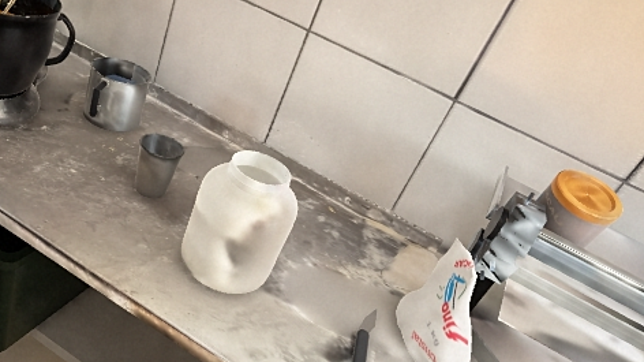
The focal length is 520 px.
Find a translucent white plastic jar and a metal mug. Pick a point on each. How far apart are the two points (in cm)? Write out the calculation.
Translucent white plastic jar: pixel (242, 224), depth ≈ 71.9 cm
Metal mug: pixel (115, 103), depth ≈ 105.0 cm
Difference across the image ≈ 34.5 cm
Depth difference = 105.0 − 71.9 = 33.1 cm
Straight-line distance = √(difference across the image² + depth difference²) = √(34.5² + 33.1²) = 47.8 cm
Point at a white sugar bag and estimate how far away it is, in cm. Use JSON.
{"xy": [441, 329], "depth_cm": 76.1}
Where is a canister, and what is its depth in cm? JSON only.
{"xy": [573, 226], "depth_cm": 79.4}
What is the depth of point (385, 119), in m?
1.07
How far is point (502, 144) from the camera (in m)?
0.99
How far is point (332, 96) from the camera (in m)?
1.10
